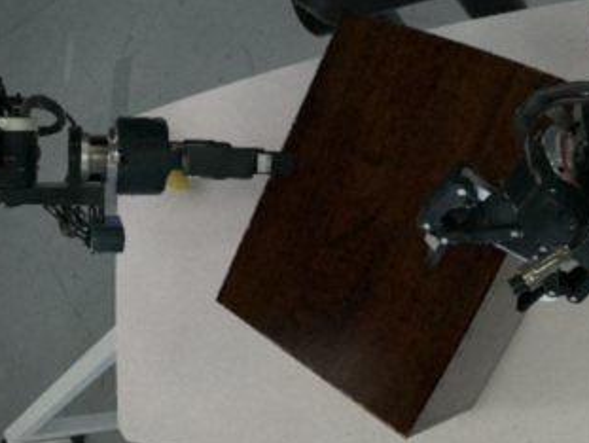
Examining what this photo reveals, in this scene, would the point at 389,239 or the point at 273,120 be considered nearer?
the point at 389,239

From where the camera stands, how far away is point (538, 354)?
63.3 cm

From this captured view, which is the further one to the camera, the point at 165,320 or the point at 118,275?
the point at 118,275

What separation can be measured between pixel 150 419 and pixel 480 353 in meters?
0.619

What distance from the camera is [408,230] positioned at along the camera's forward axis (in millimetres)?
525

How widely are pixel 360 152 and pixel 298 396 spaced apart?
1.286 ft

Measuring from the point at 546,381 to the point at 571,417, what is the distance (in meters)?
0.051

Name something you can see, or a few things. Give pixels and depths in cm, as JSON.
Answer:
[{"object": "white bar", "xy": [71, 387], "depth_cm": 146.3}]

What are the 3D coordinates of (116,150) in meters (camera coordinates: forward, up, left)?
(0.514, 0.065, 0.156)

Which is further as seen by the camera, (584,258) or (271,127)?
(271,127)

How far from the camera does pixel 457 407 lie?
0.595 m

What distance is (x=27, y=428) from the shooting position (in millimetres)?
1569

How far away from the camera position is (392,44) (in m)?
0.558

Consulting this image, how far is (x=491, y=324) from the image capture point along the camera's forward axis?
0.538 meters

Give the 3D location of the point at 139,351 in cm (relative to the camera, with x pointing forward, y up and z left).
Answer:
(98.8, -22.1, 26.7)

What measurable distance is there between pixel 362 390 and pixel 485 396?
217mm

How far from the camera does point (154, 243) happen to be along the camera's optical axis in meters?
0.999

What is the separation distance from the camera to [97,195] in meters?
0.529
